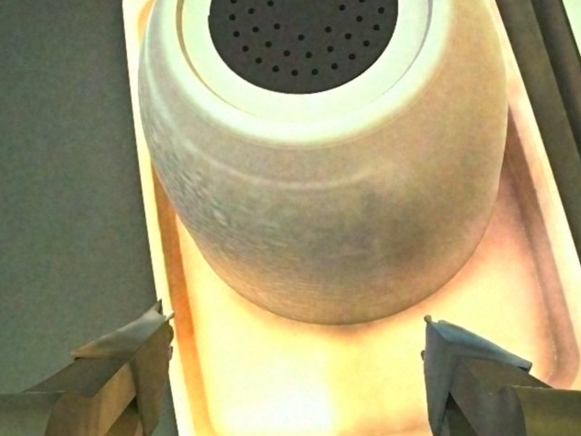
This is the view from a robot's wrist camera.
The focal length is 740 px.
- lens-to-container at pixel (261, 201) distance (centimetres): 19
- camera depth of the spot at pixel (447, 14) (centimetres): 18
- greater camera distance (the spot at pixel (154, 42), the spot at pixel (118, 253)): spot at pixel (118, 253)
- spatial distance the spot at pixel (191, 188) to the spot at pixel (118, 253) (centimetres): 10
